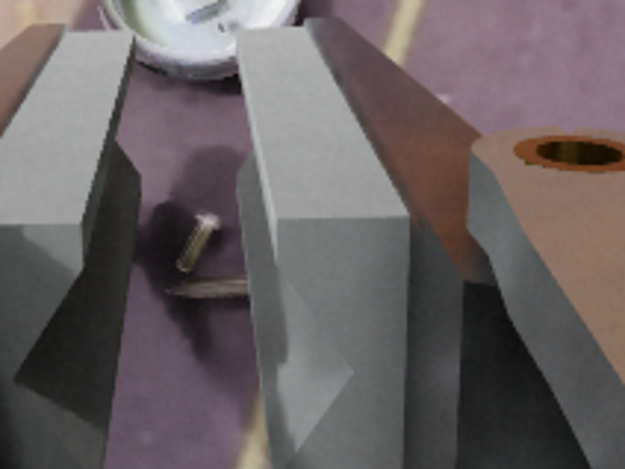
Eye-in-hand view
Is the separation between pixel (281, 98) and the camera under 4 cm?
no
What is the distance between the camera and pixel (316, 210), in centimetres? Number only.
6.3
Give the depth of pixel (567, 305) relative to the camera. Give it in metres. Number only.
0.038
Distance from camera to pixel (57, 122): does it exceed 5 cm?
yes
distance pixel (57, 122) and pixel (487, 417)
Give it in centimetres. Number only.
4.3
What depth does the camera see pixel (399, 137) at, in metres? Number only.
0.075
